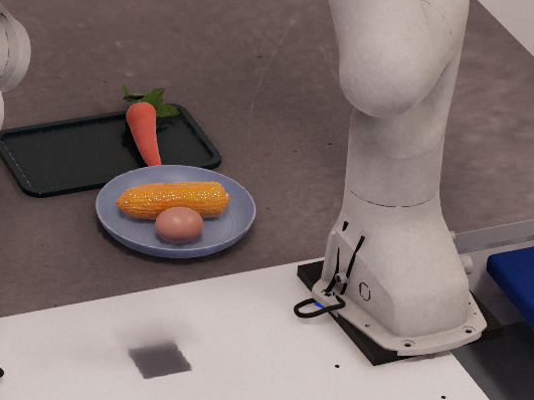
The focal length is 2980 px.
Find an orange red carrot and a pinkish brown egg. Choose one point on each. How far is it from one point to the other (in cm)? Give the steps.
Orange red carrot: pixel (139, 119), depth ≈ 384.3 cm
Pinkish brown egg: pixel (171, 223), depth ≈ 362.1 cm
Offset in the image plane ≈ 14.0 cm
Depth offset = 384.3 − 362.1 = 22.2 cm
Distance = √(offset in the image plane² + depth offset²) = √(14.0² + 22.2²) = 26.2 cm
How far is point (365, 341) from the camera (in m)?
3.46
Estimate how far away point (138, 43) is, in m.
4.08
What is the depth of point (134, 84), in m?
3.98
